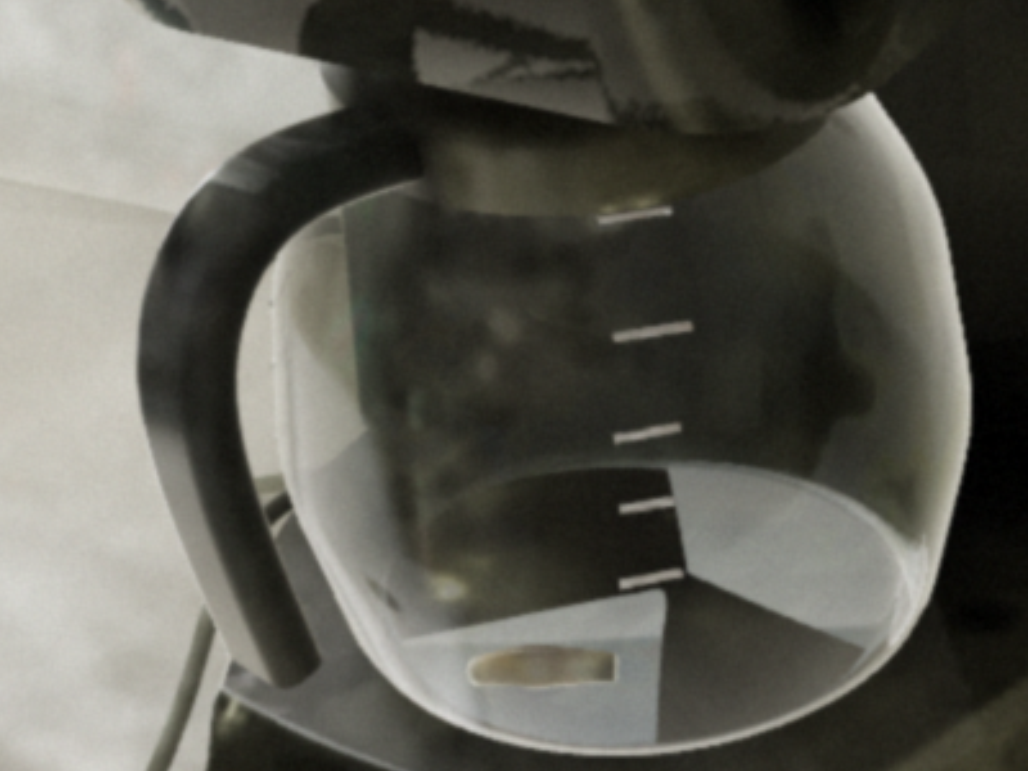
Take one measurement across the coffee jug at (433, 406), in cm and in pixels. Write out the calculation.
Physical span ≈ 17.2 cm
Edge pixels: (136, 390), (968, 437)
Span in the image = √((968 - 136)² + (437 - 390)²) = 833 px
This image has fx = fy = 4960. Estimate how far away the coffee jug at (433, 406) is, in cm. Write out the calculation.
Depth = focal length · physical span / span in the image = 4960 · 17.2 / 833 = 102.4 cm
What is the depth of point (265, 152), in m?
0.945
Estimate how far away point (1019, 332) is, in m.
1.075
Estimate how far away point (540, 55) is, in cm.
89.7
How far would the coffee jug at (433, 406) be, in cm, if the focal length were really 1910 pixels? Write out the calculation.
Depth = focal length · physical span / span in the image = 1910 · 17.2 / 833 = 39.4 cm
